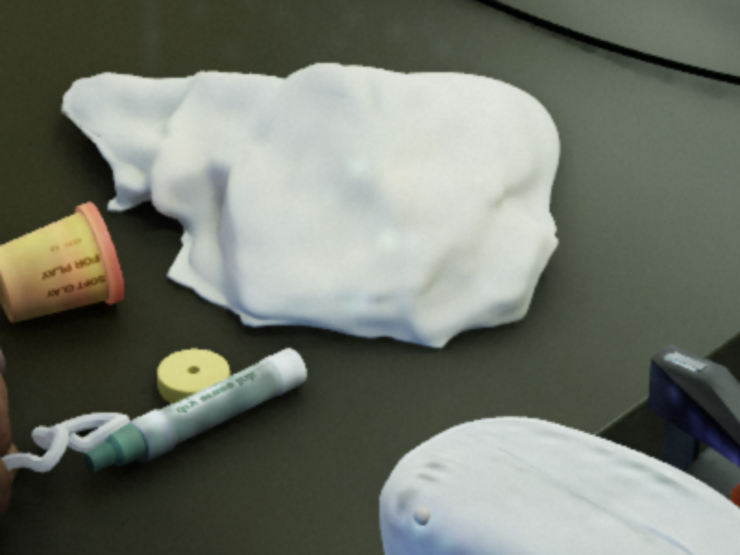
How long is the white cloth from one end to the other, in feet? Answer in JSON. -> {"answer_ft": 0.8}
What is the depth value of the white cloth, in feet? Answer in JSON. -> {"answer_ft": 5.8}
